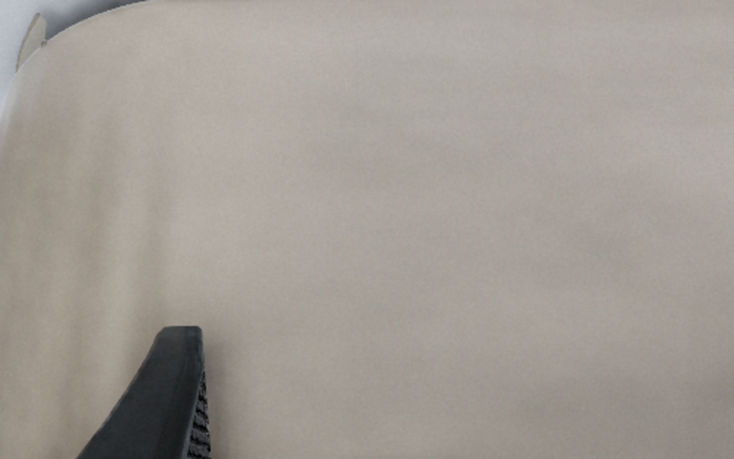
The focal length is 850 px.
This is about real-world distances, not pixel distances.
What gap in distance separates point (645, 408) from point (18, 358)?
0.100 meters

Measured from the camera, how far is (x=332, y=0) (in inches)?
7.01

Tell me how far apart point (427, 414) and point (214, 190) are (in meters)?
0.053

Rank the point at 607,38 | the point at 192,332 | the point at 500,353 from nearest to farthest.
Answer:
the point at 192,332
the point at 500,353
the point at 607,38

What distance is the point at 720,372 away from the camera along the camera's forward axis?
0.142 metres

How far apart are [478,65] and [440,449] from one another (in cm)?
7.7

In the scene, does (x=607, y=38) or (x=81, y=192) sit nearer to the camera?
(x=81, y=192)

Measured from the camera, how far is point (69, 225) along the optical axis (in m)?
0.150

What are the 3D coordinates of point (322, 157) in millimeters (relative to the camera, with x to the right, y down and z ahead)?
(-8, -13, 157)

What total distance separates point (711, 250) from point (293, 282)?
70 mm

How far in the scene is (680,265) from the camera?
0.496ft

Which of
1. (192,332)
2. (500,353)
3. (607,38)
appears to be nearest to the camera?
(192,332)

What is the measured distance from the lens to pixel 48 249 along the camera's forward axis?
148 millimetres

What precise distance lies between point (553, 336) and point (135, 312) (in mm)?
67

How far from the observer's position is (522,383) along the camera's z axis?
13.8 cm

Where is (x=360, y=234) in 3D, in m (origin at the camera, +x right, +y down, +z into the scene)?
(-0.002, 0.001, 0.149)

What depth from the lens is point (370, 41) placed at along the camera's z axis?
0.566 ft

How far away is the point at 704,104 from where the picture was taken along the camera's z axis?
0.558 ft

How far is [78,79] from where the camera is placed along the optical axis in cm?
16.9

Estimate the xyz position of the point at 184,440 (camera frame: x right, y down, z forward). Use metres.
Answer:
(-0.019, 0.022, 0.091)

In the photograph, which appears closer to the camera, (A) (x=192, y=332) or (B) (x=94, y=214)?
(A) (x=192, y=332)

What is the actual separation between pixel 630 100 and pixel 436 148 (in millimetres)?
39
